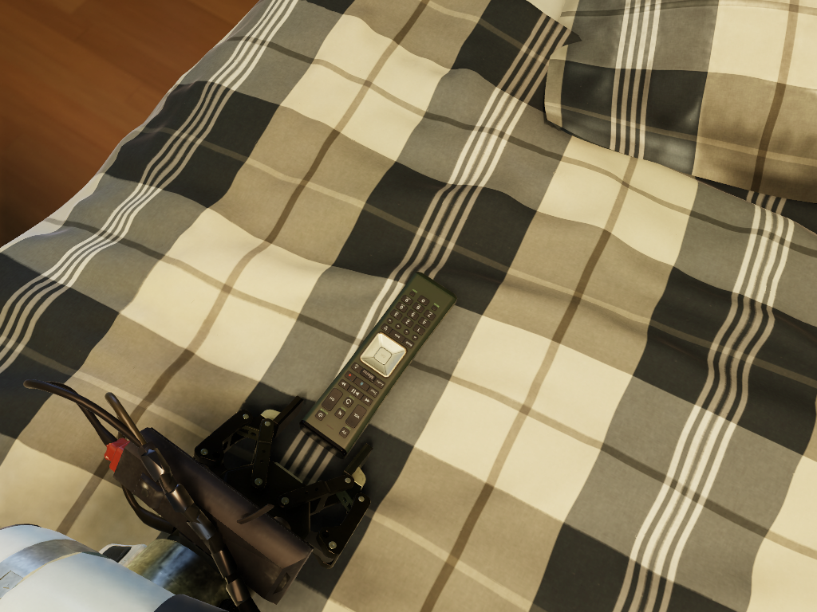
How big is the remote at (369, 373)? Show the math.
Real span ≈ 18.8 cm
Opposite edges: (319, 444), (436, 281)
Span in pixels = √((436 - 319)² + (444 - 281)²) = 201 px
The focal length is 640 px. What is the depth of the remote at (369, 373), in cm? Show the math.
Depth = focal length · real span / span in pixels = 640 · 18.8 / 201 = 59.9 cm
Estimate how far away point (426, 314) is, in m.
0.609
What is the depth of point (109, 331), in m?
0.613
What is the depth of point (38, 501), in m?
0.560
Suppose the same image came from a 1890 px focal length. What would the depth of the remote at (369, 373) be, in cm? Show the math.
Depth = focal length · real span / span in pixels = 1890 · 18.8 / 201 = 176.8 cm
